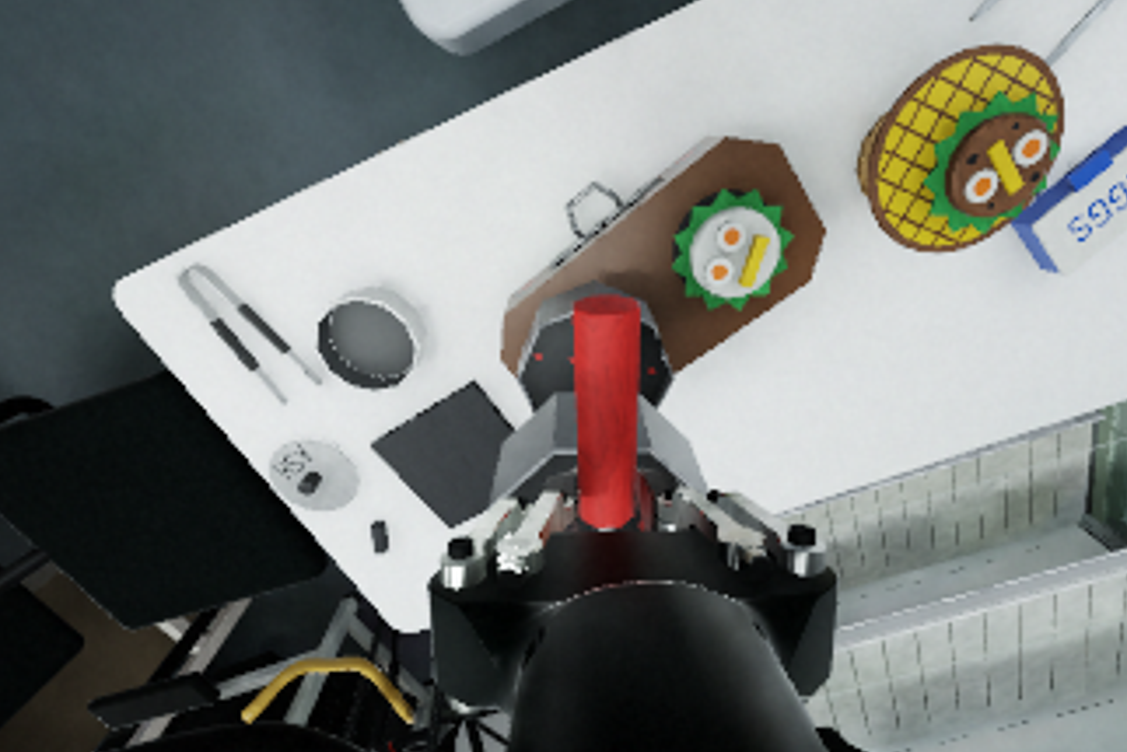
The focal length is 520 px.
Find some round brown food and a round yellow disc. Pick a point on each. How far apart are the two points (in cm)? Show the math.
Round brown food: pixel (1006, 152), depth ≈ 40.6 cm
Round yellow disc: pixel (908, 152), depth ≈ 44.0 cm
Difference in the image plane ≈ 5.8 cm
Depth difference = 44.0 − 40.6 = 3.4 cm
Straight-line distance = √(difference in the image plane² + depth difference²) = √(5.8² + 3.4²) = 6.7 cm
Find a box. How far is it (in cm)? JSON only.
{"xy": [1107, 190], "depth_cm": 51.4}
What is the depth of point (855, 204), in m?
0.55
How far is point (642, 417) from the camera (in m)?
0.32
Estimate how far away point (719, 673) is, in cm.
6.9
